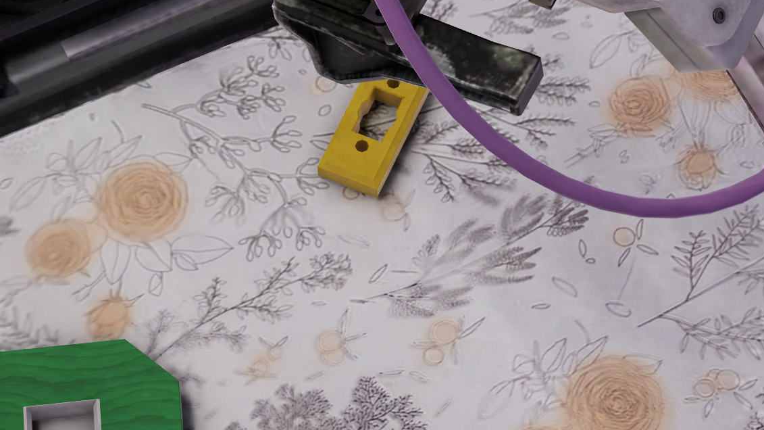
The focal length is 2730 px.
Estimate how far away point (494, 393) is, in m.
1.133
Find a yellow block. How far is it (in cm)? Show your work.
Pixel: (354, 161)
Edge pixels: (342, 116), (401, 146)
Apparent span = √((401 - 342)² + (146 - 116)²) = 66 px
Real span ≈ 2.9 cm
Distance from the camera = focal length · real span / apparent span = 2730 · 2.9 / 66 = 120.0 cm
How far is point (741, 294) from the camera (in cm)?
115.6
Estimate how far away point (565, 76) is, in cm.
121.0
